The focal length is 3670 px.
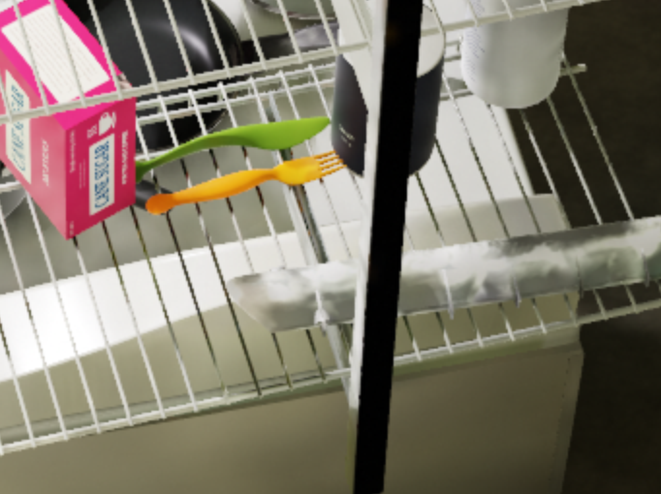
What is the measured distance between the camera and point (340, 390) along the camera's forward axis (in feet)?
10.500

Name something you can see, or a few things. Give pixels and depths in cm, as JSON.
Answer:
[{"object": "long mottled slab", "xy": [613, 258], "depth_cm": 286.7}]

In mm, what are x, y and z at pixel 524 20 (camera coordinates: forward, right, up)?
(2873, 152, 177)

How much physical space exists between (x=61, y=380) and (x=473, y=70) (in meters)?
0.450

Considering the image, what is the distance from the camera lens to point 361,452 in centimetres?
285.2

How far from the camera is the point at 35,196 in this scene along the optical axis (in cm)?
289.4

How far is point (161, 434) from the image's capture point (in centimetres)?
319.2

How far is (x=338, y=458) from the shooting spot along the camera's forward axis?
129.54 inches

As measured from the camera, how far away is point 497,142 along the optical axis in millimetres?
3337

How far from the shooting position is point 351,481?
289.5 cm

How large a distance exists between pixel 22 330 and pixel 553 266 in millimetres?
501

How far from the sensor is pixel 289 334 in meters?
3.126

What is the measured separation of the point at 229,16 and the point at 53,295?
417 millimetres

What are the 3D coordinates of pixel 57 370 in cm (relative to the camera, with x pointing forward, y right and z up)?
(308.1, -22.9, -10.4)
